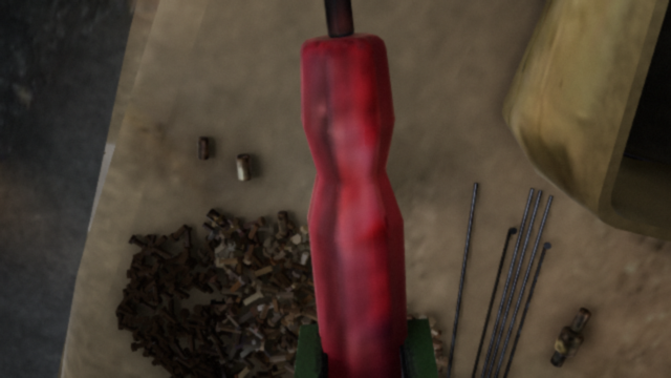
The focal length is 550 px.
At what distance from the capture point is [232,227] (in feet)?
1.021

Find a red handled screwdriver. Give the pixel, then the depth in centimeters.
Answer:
(366, 287), 13.0 centimeters

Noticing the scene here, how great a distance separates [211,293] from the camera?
32.6 cm

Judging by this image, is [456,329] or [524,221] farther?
[456,329]

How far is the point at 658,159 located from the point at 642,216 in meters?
0.060

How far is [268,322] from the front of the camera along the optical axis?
1.065ft

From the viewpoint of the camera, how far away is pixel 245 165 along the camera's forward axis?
0.968 ft

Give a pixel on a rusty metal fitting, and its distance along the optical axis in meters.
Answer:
(566, 337), 0.316 meters

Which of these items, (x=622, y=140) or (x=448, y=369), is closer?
(x=622, y=140)

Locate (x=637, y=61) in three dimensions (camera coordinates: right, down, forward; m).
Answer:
(0.098, -0.041, 0.180)

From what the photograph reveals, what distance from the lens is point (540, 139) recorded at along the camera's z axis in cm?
23.8

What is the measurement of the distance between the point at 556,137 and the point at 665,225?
0.173 feet

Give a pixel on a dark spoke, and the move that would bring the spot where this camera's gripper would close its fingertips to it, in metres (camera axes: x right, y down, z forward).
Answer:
[514, 231], offset (0.088, -0.024, 0.142)

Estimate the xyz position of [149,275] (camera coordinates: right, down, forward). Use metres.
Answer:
(-0.107, 0.050, 0.320)

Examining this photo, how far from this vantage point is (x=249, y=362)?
0.336m

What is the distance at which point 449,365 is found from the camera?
1.107 ft

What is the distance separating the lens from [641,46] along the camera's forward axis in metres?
0.178

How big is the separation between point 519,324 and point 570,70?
0.547ft

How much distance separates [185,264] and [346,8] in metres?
0.230

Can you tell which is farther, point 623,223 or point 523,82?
point 523,82
